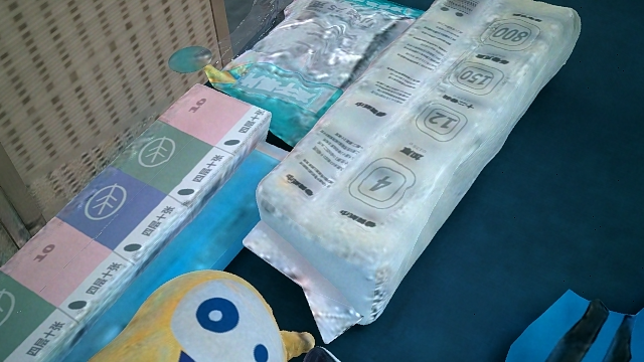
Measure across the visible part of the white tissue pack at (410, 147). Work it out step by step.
Actual size ≈ 12.6 cm
Endpoints: (340, 96), (467, 189)
Size in the image = √((467 − 340)² + (189 − 96)²) = 157 px
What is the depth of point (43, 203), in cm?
102.4
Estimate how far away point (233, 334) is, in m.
0.39
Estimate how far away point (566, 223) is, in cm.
54.1
